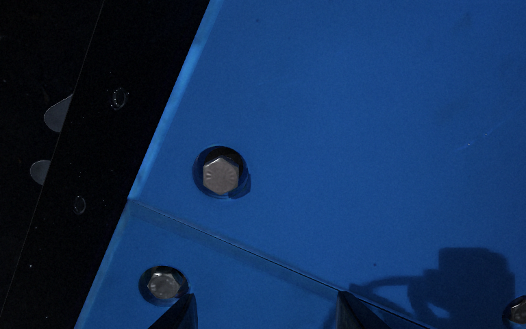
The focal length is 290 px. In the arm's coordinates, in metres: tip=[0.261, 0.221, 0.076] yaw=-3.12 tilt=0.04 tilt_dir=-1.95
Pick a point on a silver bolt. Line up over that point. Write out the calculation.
Silver bolt: pixel (225, 177)
Going straight down, the gripper lands at: (258, 179)
Error right in the image ≈ -0.023 m
Error up in the image ≈ 0.005 m
Image right, in the arm's axes = (cos(yaw), sin(yaw)) = (cos(-3.12), sin(-3.12)) = (-1.000, -0.022)
Image up, in the arm's axes = (-sin(yaw), cos(yaw)) = (0.022, -1.000)
Move = error right · image right + error up · image up = -0.023 · (-1.000, -0.022) + 0.005 · (0.022, -1.000) = (0.023, -0.004) m
New position = tip + move = (0.261, 0.221) + (0.023, -0.004) = (0.284, 0.217) m
Distance to move = √(0.023² + (-0.004)²) = 0.023 m
Lined up before moving (within 0.02 m)? 0.023 ≥ 0.02, so no
